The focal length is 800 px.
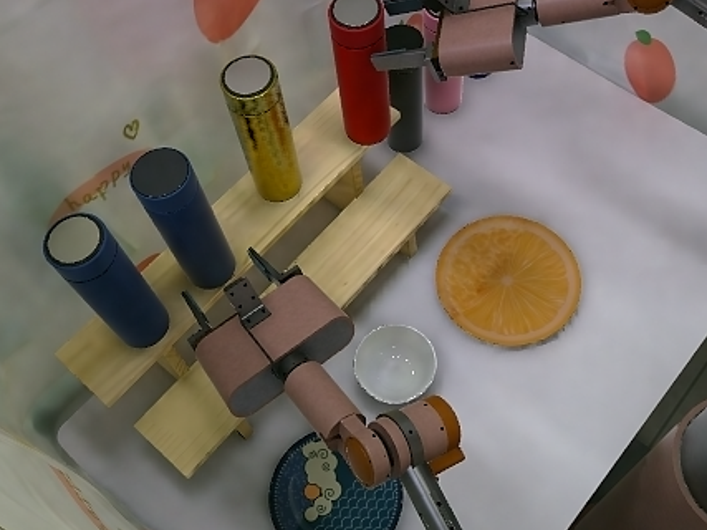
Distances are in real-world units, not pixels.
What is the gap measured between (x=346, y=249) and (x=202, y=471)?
355 mm

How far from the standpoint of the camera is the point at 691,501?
93.3 cm

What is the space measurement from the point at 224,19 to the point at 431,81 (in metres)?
0.42

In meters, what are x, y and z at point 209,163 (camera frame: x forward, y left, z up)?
(1.075, 0.194, 0.138)

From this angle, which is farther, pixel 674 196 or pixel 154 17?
pixel 674 196

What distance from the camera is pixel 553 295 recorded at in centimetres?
114.2

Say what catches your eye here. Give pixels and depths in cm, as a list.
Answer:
- orange round plate (524, 287): 115.3 cm
- blue thermos (128, 310): 88.0 cm
- red cylinder (350, 19): 88.9 cm
- blue cylinder (72, 254): 77.9 cm
- red thermos (371, 88): 97.4 cm

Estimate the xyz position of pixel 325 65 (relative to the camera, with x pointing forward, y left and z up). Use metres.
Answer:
(1.160, 0.041, 0.293)

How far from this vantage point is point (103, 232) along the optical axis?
788 mm

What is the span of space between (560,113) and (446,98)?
19.2 cm

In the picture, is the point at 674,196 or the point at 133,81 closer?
the point at 133,81

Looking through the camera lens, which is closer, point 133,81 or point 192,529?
point 133,81

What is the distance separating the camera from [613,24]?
1.26 metres

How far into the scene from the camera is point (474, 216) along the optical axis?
3.995 ft

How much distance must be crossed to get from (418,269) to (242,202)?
289 millimetres

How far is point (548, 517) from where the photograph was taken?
3.323ft

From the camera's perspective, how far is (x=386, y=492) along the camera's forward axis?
1035mm

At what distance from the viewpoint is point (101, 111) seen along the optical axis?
862mm
